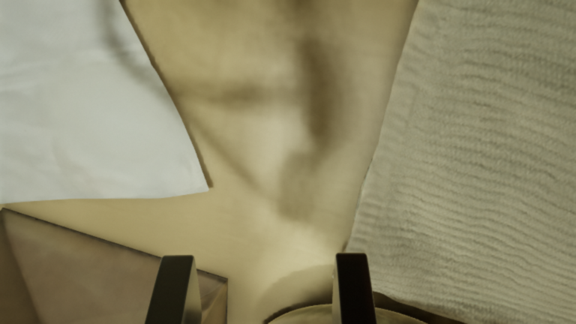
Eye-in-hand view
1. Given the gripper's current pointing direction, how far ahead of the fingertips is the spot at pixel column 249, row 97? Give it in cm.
Close to 15.3 cm.
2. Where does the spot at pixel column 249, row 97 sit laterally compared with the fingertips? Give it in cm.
About 1.4 cm left, I think.
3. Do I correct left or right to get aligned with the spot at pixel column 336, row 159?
For the spot at pixel column 336, row 159, it's right.
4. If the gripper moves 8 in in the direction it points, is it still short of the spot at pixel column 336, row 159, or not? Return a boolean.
false
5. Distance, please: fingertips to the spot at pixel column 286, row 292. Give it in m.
Distance is 0.247 m.
